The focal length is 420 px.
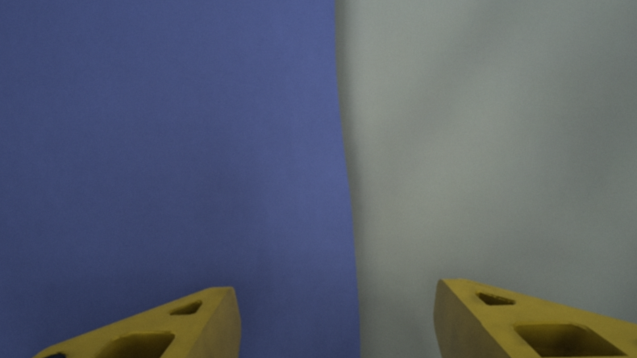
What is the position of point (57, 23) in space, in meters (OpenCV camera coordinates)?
(-0.071, -0.042, 0.108)

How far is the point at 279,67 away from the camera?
109mm

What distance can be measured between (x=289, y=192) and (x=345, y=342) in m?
0.046

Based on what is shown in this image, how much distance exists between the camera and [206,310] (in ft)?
0.250

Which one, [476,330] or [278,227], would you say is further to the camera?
[278,227]

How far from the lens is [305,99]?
110 millimetres

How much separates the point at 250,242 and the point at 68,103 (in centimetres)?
6.3

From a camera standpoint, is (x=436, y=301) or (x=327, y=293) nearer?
(x=436, y=301)

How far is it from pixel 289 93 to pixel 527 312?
72 millimetres

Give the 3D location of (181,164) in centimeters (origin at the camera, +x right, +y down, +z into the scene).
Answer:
(-3.8, -0.4, 11.2)

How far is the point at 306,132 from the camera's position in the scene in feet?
0.363

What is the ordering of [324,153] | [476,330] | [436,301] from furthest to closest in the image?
[324,153], [436,301], [476,330]

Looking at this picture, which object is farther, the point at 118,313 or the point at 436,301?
the point at 118,313

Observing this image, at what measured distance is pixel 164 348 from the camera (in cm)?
7.1

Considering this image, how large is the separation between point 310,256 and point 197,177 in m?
0.038

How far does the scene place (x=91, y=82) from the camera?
110 millimetres

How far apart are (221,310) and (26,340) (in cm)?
8.2

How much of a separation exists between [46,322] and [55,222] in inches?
1.23

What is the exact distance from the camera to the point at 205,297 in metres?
0.083

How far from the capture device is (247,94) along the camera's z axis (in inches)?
4.31

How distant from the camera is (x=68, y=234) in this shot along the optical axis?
11.5cm

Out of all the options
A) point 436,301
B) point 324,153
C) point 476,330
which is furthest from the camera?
point 324,153

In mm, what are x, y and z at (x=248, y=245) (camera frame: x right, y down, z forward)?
(-20, 19, 114)
